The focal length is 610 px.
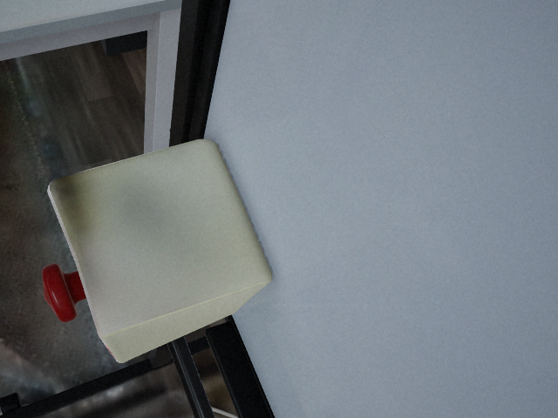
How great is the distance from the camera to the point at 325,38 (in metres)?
0.213

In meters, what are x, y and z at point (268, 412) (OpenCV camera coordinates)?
(-0.007, 0.146, 0.439)

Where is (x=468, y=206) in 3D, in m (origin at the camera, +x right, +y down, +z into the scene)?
(0.053, -0.001, 0.170)

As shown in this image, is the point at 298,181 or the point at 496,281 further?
the point at 298,181

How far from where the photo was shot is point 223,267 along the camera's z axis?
0.334 meters

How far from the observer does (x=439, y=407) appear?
0.218m

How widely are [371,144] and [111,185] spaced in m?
0.183

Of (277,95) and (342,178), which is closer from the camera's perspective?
(342,178)

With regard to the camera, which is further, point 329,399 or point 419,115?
point 329,399

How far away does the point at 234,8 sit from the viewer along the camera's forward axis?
0.913ft

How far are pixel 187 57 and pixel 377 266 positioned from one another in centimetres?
17.5

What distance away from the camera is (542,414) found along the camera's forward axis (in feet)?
0.551

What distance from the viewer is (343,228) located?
0.245 m

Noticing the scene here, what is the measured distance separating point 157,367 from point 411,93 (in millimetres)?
1093

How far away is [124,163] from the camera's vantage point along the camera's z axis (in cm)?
34.7

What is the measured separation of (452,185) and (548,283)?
0.038 m

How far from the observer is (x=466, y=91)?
0.157 meters
